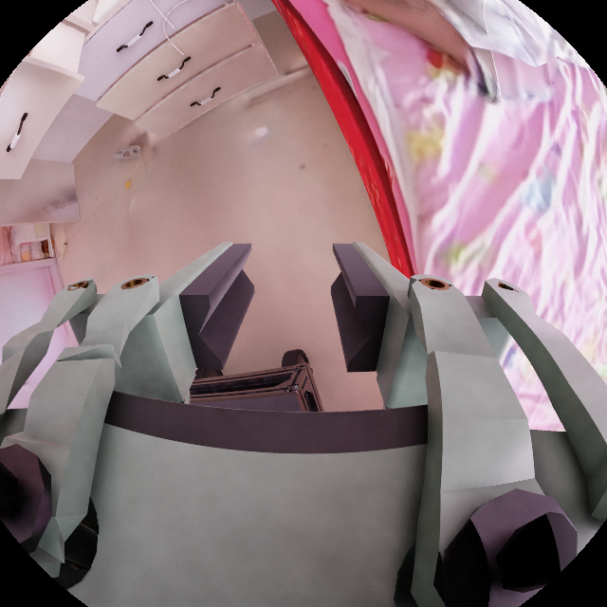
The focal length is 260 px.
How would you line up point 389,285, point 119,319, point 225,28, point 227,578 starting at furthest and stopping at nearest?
point 225,28 > point 389,285 > point 119,319 > point 227,578

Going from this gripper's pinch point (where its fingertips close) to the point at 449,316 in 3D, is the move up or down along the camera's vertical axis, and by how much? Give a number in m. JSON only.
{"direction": "down", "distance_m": 0.016}

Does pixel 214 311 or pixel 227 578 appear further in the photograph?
pixel 214 311

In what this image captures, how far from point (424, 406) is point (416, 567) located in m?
0.017

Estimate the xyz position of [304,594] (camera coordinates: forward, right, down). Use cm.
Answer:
(0.9, 0.0, 1.9)

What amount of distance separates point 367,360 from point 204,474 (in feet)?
0.164

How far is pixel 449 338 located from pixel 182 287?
5.5 cm

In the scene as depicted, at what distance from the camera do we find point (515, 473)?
12mm

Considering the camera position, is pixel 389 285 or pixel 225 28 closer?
pixel 389 285

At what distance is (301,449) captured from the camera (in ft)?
0.068

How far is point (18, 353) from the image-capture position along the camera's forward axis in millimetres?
21

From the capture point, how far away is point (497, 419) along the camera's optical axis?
0.016m

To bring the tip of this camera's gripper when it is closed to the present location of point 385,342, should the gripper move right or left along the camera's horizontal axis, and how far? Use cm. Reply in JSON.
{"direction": "right", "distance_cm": 2.3}

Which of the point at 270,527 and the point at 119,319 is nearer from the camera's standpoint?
the point at 270,527

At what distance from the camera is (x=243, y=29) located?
360mm

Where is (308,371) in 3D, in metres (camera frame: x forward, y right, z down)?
(0.575, 0.012, 0.156)

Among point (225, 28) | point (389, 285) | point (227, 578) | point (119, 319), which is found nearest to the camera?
point (227, 578)

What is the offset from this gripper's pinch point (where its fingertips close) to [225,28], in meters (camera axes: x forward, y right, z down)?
(0.237, -0.184, -0.647)

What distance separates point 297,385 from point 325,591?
508mm

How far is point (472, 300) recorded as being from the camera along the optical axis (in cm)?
4.9

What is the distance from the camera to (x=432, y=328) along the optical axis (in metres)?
0.032

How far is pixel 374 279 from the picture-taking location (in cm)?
6.2

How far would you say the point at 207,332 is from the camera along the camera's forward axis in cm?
6.2

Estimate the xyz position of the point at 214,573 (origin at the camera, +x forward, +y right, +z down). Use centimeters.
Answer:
(1.0, -0.6, 1.8)

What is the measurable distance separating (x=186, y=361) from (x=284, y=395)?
44.3cm

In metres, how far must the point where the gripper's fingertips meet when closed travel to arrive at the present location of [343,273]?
0.035
